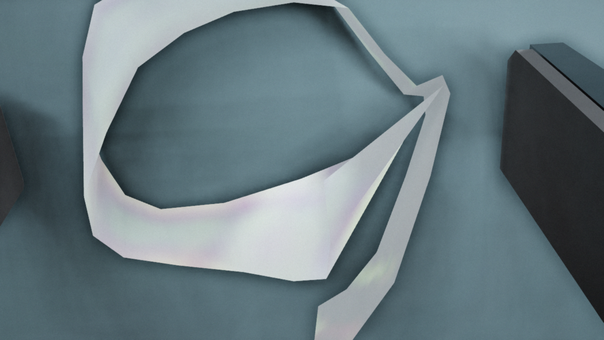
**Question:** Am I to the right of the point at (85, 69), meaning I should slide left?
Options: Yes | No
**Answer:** Yes

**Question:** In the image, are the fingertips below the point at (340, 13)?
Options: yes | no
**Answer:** yes

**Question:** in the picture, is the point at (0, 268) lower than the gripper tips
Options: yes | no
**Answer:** yes

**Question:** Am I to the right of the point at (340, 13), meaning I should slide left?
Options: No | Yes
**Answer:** No

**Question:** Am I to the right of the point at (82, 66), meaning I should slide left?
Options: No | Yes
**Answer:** Yes

